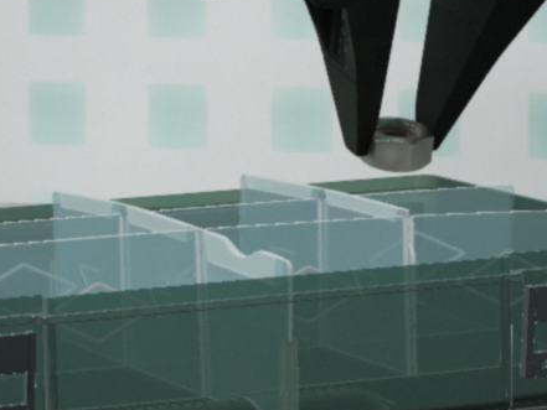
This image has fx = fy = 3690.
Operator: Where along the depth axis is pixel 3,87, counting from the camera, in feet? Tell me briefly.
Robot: Looks like 5.6 ft.
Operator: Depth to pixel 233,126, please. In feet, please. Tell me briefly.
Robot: I'd say 5.4 ft.
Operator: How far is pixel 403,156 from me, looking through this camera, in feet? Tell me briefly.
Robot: Roughly 4.2 ft from the viewpoint.
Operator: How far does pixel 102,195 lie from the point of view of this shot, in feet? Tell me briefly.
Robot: Somewhere near 5.5 ft.
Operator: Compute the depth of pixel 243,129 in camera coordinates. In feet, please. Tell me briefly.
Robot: 5.4 ft or so.
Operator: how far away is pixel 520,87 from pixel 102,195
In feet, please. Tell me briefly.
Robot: Close to 0.7 ft.
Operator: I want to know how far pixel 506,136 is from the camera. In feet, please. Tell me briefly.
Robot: Depth: 5.3 ft.
